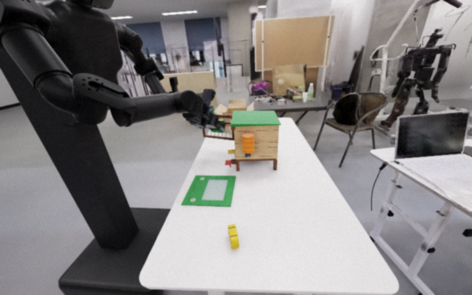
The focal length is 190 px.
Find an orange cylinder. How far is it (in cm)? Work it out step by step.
Location: (249, 145)
Edges: (248, 132), (248, 153)
Span in the image = 153 - 132 = 21 px
Physical span ~ 8.0 cm
Depth = focal length * physical span / span in the image = 190 * 8.0 / 21 = 72.4 cm
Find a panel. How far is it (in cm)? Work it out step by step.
Location: (221, 195)
Edges: (188, 189), (233, 191)
Span in the image = sqrt((233 - 188)**2 + (191 - 189)**2) = 45 px
Physical span ~ 17.5 cm
Depth = focal length * physical span / span in the image = 190 * 17.5 / 45 = 73.9 cm
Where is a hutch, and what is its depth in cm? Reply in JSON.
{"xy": [266, 130], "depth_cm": 75.1}
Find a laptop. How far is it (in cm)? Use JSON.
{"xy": [430, 141], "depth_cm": 101.6}
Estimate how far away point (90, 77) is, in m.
0.47
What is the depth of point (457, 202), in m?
0.74
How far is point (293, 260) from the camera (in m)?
0.47
